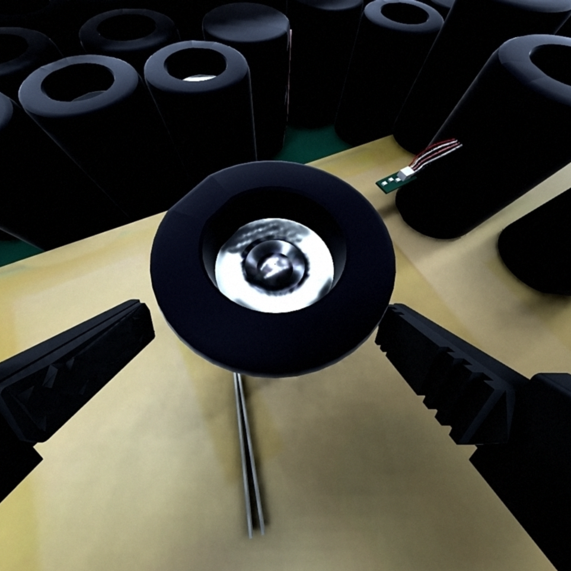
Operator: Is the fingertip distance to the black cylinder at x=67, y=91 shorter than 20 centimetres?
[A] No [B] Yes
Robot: [A]
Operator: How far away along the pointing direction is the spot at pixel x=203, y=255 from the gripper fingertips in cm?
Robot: 0.5 centimetres.
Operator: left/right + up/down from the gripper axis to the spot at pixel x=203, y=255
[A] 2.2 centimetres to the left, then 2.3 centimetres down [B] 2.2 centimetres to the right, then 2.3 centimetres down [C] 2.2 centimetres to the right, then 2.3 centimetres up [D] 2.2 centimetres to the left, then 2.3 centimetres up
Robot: [D]
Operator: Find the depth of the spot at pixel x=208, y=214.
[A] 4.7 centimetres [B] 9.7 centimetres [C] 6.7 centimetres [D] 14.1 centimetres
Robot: [C]
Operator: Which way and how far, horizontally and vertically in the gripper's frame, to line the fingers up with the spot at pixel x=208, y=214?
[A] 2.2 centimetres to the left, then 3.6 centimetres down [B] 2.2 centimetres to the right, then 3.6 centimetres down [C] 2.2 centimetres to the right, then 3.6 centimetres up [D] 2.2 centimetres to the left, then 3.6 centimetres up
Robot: [D]
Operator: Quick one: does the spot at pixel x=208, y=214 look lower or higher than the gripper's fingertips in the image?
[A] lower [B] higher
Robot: [B]
